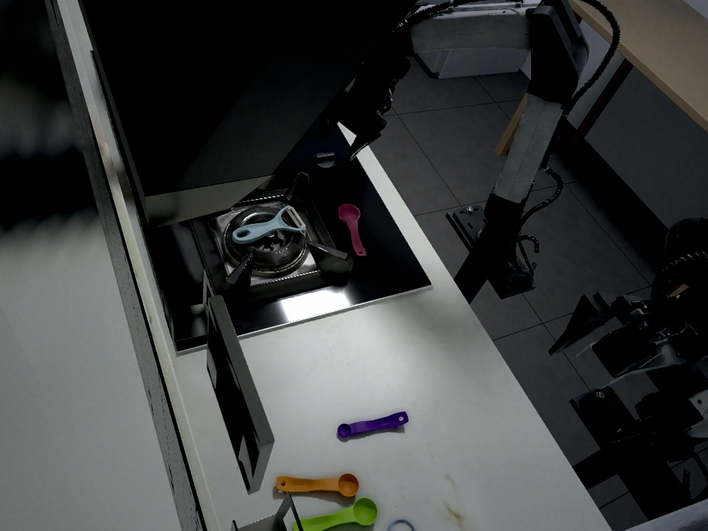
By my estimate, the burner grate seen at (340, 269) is thirty-six inches from the camera.
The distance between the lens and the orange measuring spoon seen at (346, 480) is thirty inches.
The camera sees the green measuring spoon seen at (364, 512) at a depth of twenty-nine inches.
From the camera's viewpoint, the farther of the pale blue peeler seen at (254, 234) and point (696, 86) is point (696, 86).
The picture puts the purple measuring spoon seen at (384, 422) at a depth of thirty-two inches.
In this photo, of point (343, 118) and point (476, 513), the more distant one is point (343, 118).
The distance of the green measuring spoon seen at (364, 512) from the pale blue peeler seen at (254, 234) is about eighteen inches.
